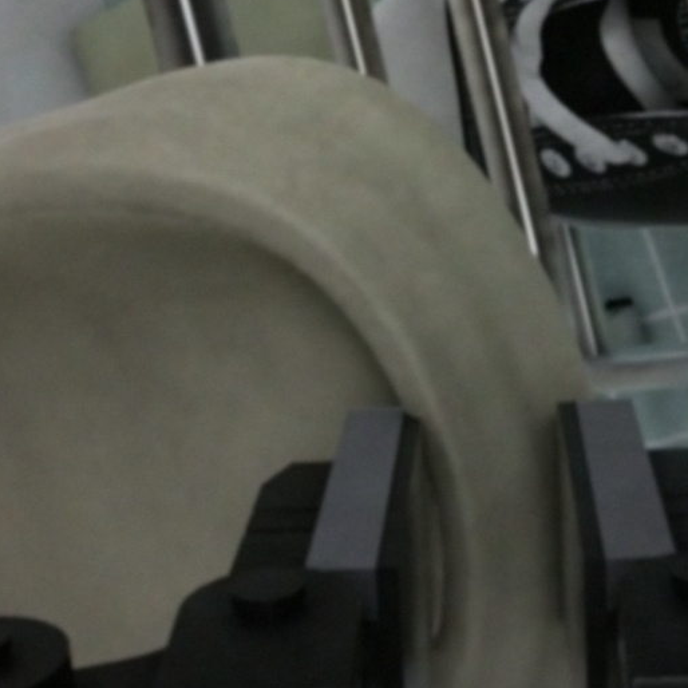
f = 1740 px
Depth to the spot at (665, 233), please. approximately 62.4 cm
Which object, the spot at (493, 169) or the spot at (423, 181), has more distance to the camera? the spot at (493, 169)
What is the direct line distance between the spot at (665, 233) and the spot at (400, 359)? approximately 48.7 cm
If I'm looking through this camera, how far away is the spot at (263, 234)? approximately 15.7 cm
